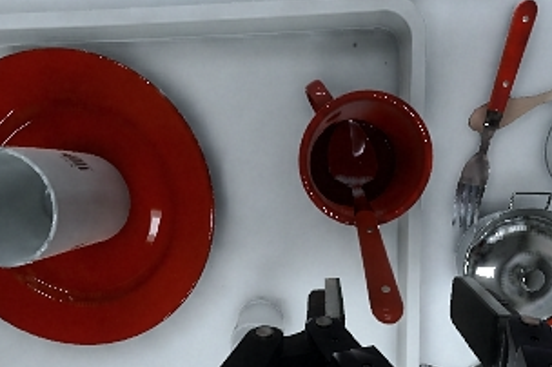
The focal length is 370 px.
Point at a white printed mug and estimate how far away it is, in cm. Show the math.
Pixel: (59, 193)
Opposite edges: (29, 147), (29, 262)
Size in pixels = 262 - 147 = 115 px
Physical size ≈ 7.8 cm
Depth = focal length · physical size / size in pixels = 370 · 7.8 / 115 = 25.1 cm
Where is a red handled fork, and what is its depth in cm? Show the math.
Pixel: (511, 60)
Opposite edges: (460, 226), (525, 0)
Size in pixels = √((525 - 460)² + (226 - 0)²) = 235 px
Physical size ≈ 18.7 cm
Depth = focal length · physical size / size in pixels = 370 · 18.7 / 235 = 29.4 cm
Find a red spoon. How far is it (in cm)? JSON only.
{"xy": [353, 169], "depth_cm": 31.1}
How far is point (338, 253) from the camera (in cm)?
34.4
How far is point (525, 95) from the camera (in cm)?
32.3
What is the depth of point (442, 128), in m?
0.33
